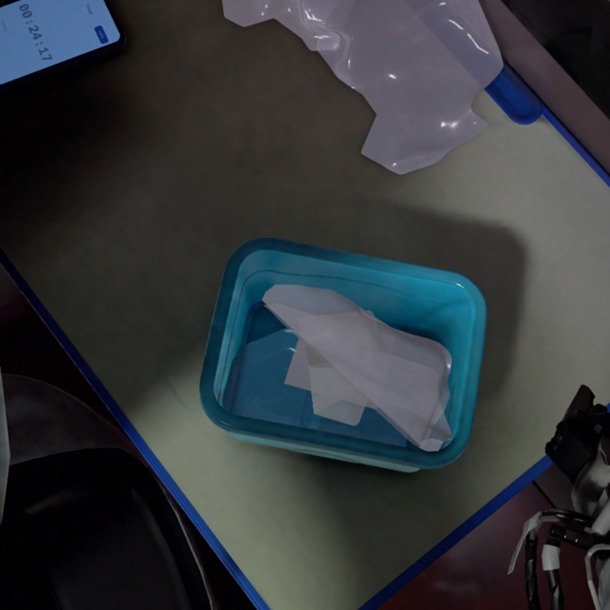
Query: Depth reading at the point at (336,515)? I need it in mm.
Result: 887
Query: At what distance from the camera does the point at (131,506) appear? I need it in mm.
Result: 1416
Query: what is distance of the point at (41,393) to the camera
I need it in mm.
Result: 1359
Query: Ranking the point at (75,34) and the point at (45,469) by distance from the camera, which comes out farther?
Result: point at (45,469)
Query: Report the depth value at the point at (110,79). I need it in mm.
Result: 1000
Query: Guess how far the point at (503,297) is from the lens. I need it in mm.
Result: 951
